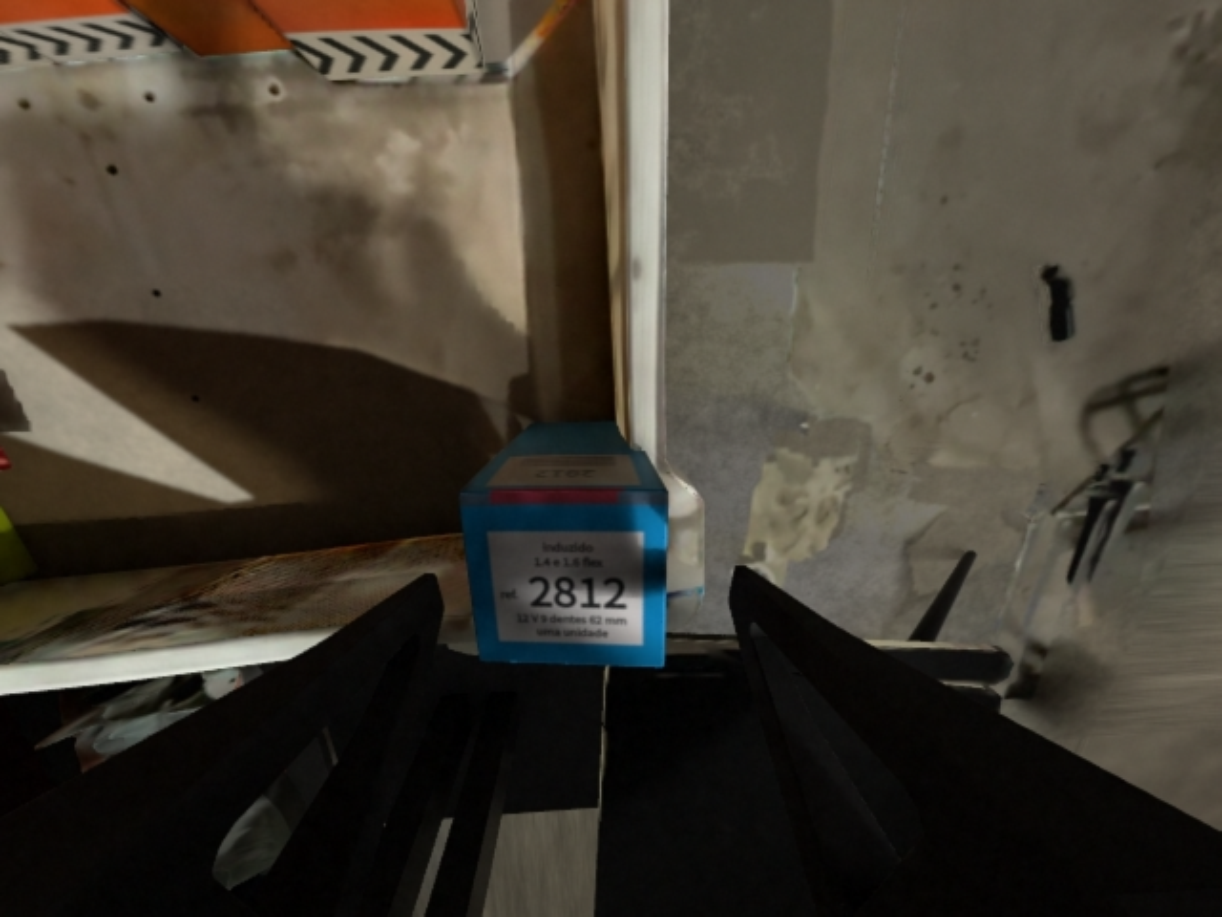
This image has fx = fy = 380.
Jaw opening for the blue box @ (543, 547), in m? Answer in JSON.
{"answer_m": 0.062}
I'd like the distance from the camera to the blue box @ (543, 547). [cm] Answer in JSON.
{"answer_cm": 11.7}
